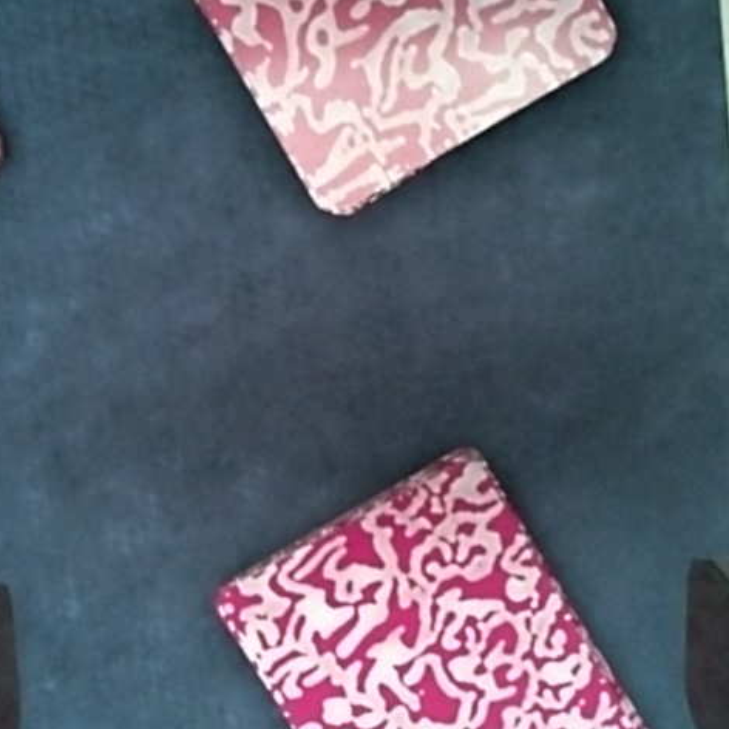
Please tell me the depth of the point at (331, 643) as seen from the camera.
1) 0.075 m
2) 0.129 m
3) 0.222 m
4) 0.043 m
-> 3
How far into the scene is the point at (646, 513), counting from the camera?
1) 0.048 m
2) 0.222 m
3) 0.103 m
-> 2
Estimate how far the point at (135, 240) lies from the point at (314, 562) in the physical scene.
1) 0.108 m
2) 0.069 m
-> 2
